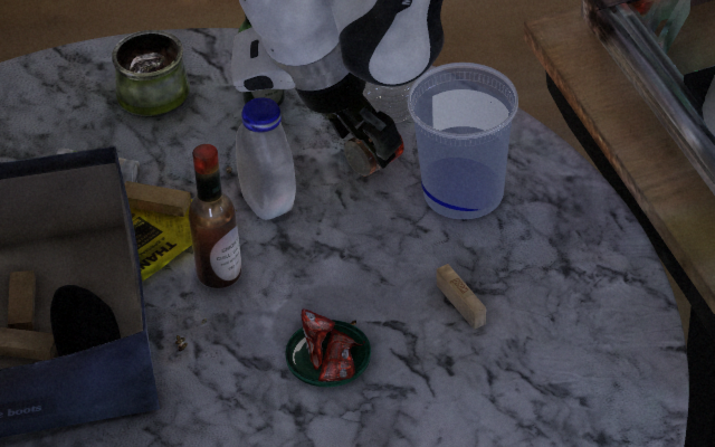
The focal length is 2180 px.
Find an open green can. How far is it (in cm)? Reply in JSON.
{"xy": [151, 89], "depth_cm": 246.6}
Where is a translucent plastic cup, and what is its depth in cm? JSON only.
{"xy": [466, 116], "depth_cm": 236.9}
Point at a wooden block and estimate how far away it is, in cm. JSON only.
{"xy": [468, 307], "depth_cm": 223.0}
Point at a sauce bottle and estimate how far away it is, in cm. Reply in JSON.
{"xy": [211, 225], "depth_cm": 222.6}
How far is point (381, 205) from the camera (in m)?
2.376
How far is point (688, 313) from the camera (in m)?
3.257
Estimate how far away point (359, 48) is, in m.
2.069
